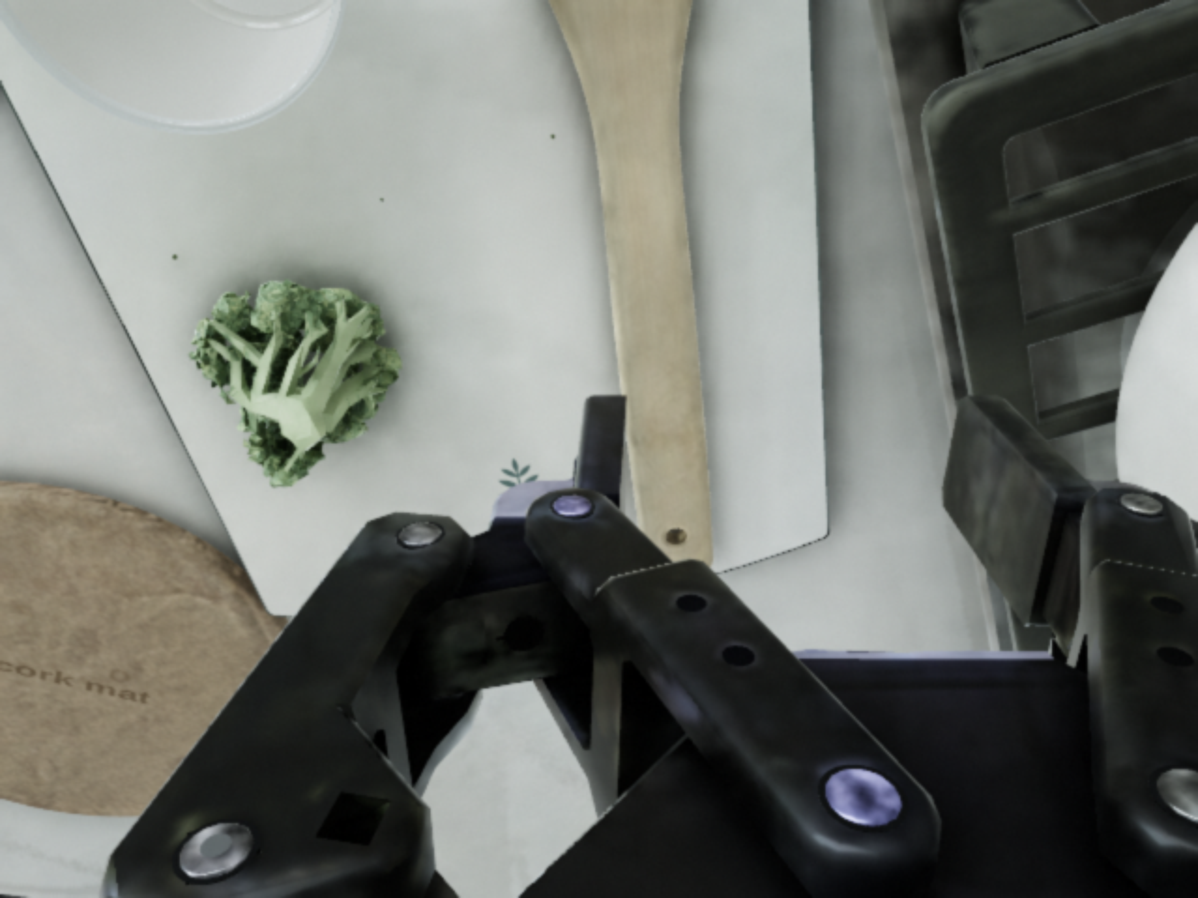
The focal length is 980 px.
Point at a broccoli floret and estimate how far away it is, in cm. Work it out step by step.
Position in the image: (294, 412)
Edges: (258, 289), (347, 441)
Size in the image = sqrt((347 - 258)^2 + (441 - 289)^2) = 176 px
Real size ≈ 5.4 cm
Distance from the camera = focal length * real size / size in the image = 980 * 5.4 / 176 = 30.1 cm
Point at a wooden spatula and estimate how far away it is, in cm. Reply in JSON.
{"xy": [642, 174], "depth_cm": 27.1}
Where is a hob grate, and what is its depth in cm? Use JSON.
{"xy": [1037, 73], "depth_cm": 22.8}
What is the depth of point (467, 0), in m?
0.250
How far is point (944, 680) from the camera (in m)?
0.098
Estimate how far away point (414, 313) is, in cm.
30.1
